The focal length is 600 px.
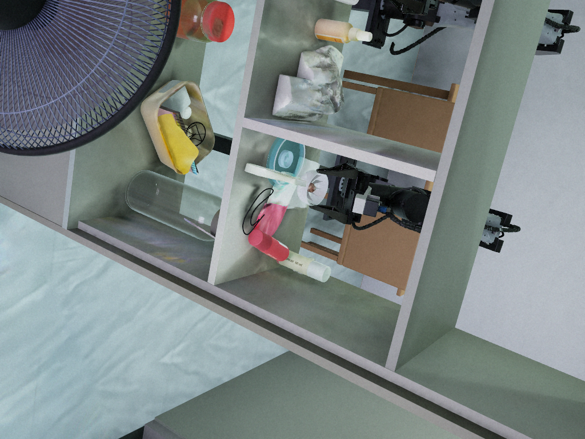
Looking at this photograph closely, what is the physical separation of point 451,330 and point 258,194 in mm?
447

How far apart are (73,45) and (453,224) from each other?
24.74 inches

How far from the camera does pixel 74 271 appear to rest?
249.9 cm

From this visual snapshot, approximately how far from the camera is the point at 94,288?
2619 millimetres

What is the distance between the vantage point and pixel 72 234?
50.64 inches

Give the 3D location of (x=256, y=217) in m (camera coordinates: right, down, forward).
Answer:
(-0.070, -0.004, 1.156)

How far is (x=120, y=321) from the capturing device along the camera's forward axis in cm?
281.4

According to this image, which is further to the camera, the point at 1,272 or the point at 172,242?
the point at 1,272

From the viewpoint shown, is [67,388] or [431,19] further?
[67,388]

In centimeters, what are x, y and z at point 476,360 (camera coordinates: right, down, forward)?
(31.5, 24.1, 102.1)

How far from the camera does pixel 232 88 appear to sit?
295.9 cm

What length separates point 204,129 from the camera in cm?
148.8

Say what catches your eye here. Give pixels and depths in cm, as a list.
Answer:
- clear bottle (183,199): 130.6 cm
- black fan (56,88): 92.9 cm
- crumpled cloth (321,68): 113.0 cm
- cream spray can (294,258): 123.9 cm
- beige basket (148,115): 134.2 cm

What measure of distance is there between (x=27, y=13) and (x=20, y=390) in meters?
2.021

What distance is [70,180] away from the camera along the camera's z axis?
127.2cm

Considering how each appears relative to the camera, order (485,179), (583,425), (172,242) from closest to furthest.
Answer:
(583,425), (485,179), (172,242)

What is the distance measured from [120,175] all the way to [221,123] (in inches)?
64.80

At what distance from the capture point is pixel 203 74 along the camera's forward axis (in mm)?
2765
